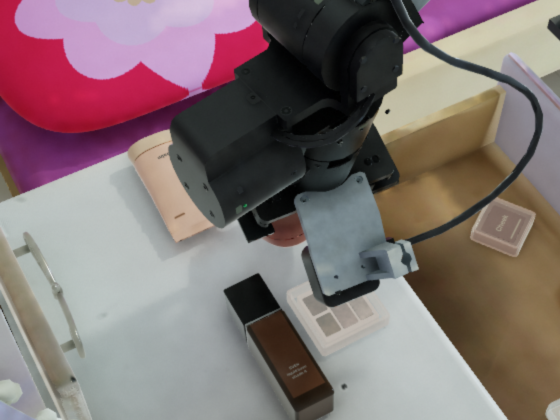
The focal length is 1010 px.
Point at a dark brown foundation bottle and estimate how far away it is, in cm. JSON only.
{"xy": [293, 385], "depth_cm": 70.2}
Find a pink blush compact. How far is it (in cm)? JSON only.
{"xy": [499, 215], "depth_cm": 99.8}
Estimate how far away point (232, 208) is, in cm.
56.3
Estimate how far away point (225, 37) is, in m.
1.155
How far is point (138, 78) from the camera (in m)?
1.120
